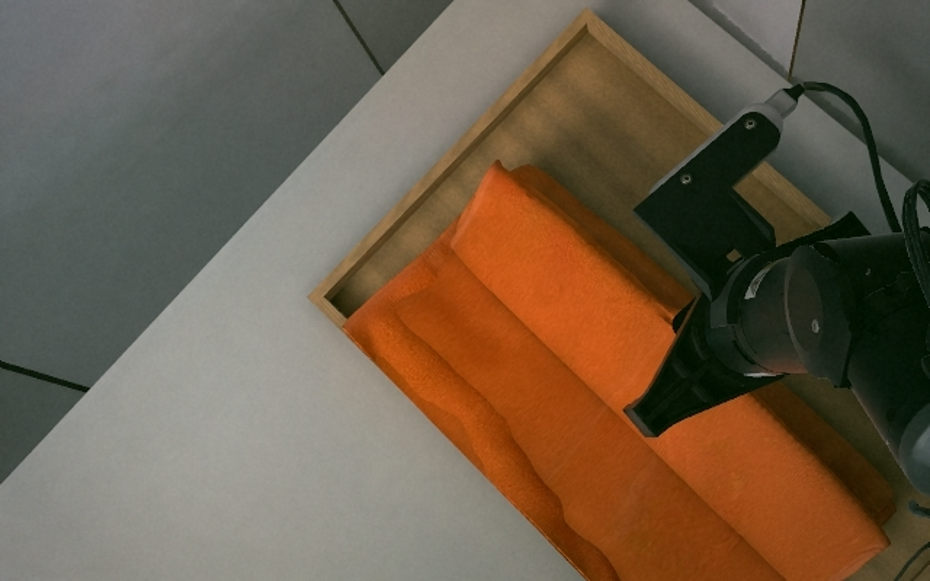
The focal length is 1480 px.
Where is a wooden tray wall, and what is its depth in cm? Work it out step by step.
Location: (340, 273)
Opposite edges: (313, 303), (593, 13)
Size in pixels = sqrt((593 - 313)**2 + (303 - 13)**2) = 403 px
Physical size ~ 27.0 cm
Distance from the camera = focal length * physical size / size in pixels = 1480 * 27.0 / 403 = 99.2 cm
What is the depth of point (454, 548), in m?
0.97
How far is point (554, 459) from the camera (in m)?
0.93
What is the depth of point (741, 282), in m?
0.73
